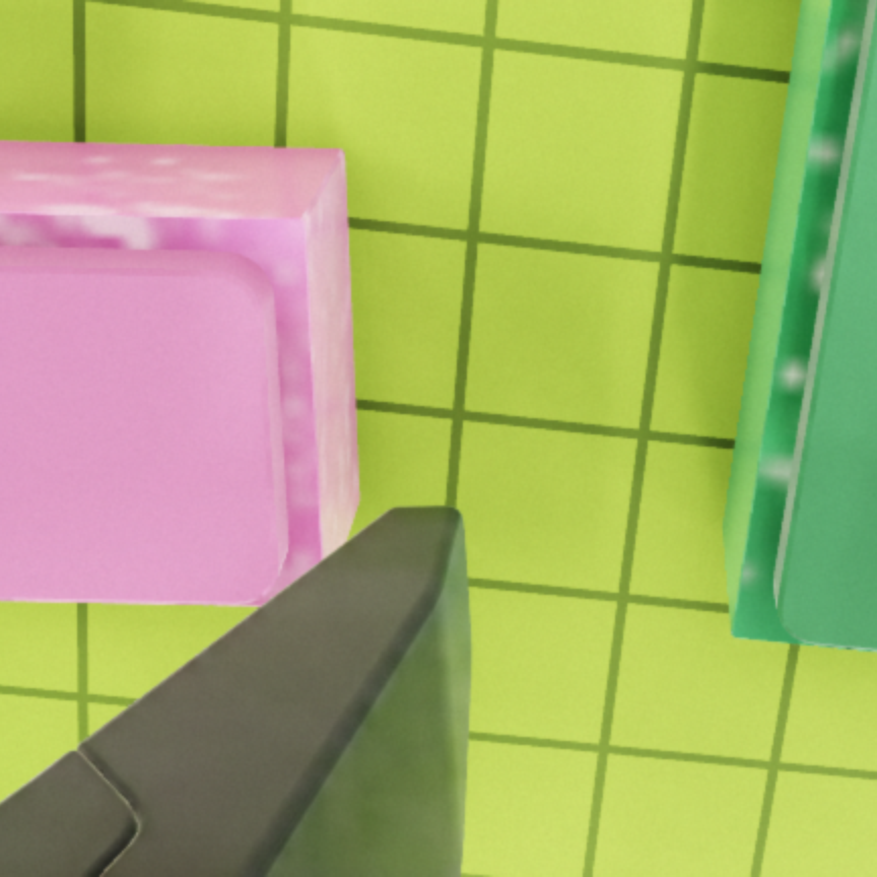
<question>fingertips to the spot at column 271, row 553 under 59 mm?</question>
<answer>Yes</answer>
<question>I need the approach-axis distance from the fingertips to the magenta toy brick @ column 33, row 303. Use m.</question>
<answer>~0.028 m</answer>
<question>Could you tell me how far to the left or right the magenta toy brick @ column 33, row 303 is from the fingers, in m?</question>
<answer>0.050 m left</answer>
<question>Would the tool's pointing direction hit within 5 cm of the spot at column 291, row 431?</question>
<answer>Yes</answer>
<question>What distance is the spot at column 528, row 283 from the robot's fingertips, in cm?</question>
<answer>~5.3 cm</answer>
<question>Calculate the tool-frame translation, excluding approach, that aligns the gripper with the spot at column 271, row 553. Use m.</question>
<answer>0.035 m left; 0.013 m down</answer>
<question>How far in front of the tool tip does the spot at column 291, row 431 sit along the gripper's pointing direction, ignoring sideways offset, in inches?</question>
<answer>~1.3 in</answer>
